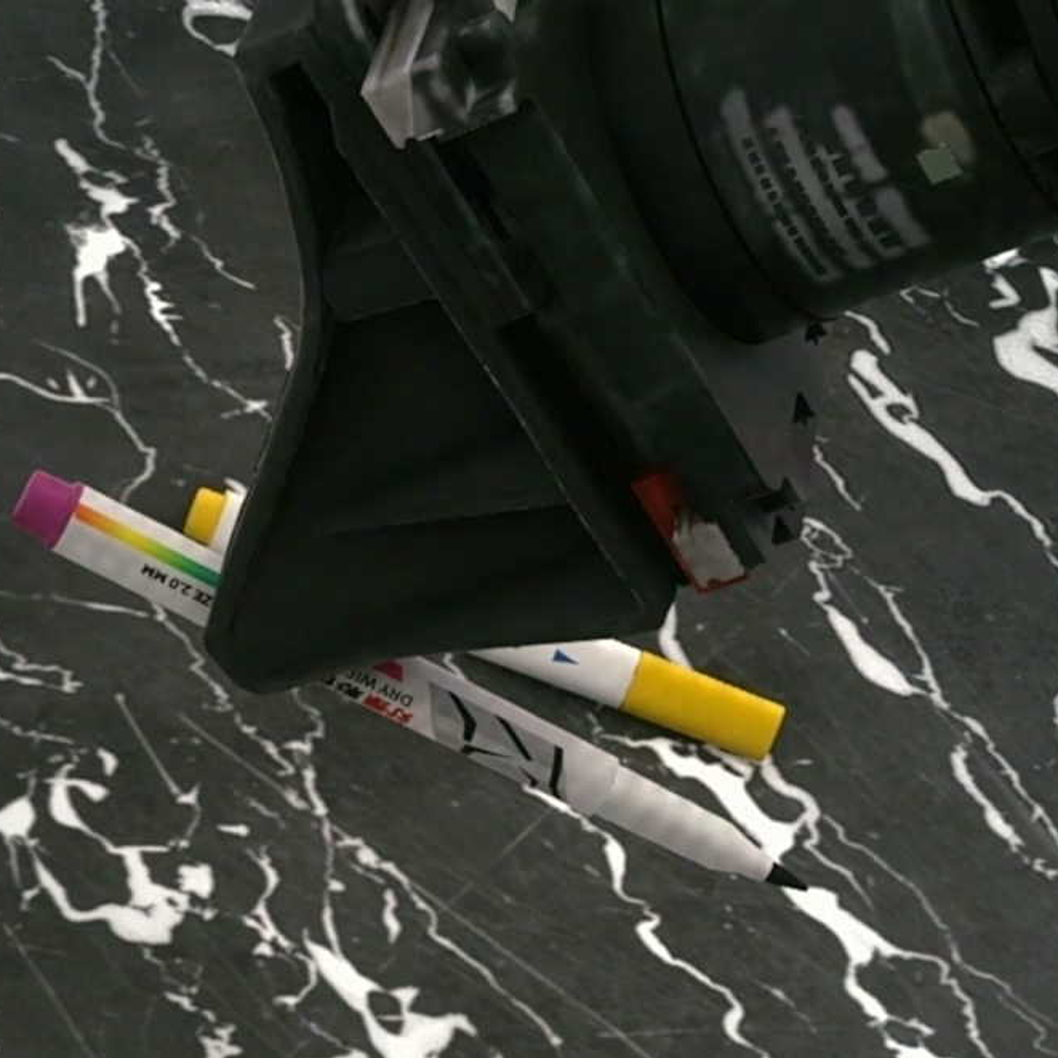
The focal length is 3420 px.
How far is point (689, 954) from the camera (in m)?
0.63
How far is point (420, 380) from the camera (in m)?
0.47
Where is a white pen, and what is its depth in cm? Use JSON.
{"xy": [391, 687], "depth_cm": 51.8}
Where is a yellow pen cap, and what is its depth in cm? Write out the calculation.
Location: (697, 706)
Endpoints: (632, 680), (774, 737)
Span in the image = √((774 − 632)² + (737 − 680)²) = 153 px
Actual span ≈ 3.0 cm
Depth = focal length × actual span ÷ span in the image = 3420 × 3.0 ÷ 153 = 67.1 cm
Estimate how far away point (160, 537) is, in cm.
51.2
